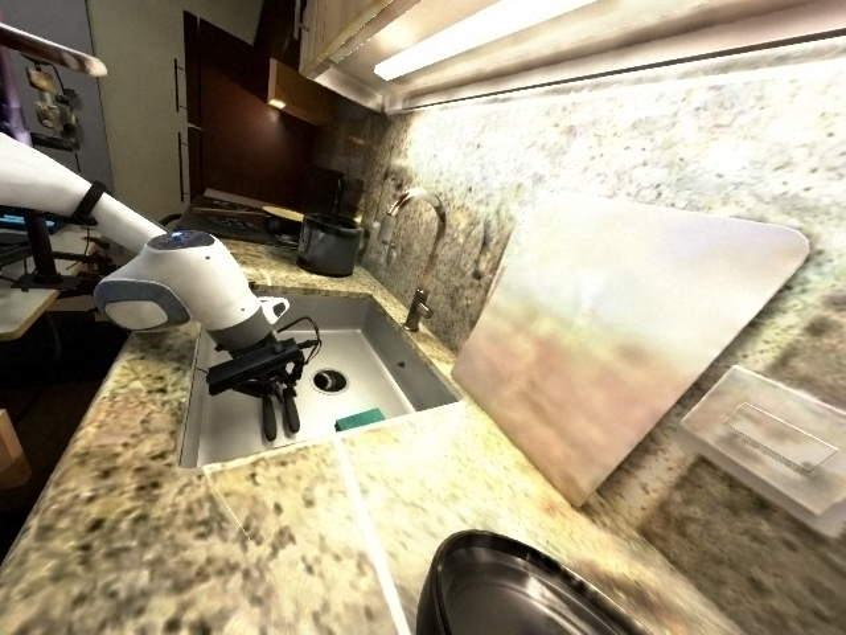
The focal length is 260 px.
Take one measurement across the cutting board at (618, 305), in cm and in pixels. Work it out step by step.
Real span ≈ 32.5 cm
Opposite edges: (531, 226), (697, 378)
Span in the image = √((697 − 531)² + (378 − 226)²) = 225 px
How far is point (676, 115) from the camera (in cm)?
34.9
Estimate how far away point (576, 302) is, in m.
0.414
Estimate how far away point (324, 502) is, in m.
0.287
